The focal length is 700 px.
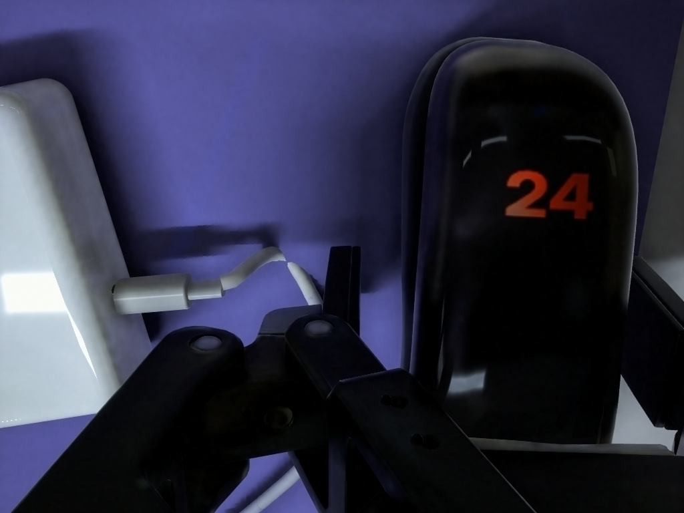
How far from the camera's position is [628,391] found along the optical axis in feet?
0.618

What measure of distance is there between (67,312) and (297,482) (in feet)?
0.293

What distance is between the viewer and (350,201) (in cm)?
16.8

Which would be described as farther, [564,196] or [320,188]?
[320,188]

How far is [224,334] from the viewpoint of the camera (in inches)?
4.62

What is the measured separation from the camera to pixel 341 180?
16.6 centimetres

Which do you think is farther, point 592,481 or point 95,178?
point 95,178

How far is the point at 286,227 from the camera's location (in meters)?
0.172

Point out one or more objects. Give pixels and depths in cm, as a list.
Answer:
- small usb plug (170, 293): 15.6 cm
- thin white cable (236, 277): 15.8 cm

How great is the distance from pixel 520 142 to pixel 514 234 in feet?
0.050

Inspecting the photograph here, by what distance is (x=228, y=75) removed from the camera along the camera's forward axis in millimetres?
158

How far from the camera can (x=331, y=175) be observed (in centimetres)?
16.6

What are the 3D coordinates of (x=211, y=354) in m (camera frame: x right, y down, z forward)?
(-0.021, 0.016, 0.112)

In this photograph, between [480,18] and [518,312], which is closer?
[518,312]

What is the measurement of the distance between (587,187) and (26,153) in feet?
0.343

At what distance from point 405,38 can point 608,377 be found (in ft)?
0.270

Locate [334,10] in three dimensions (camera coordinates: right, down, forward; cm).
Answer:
(-0.2, -5.3, 15.1)

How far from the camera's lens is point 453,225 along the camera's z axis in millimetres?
118
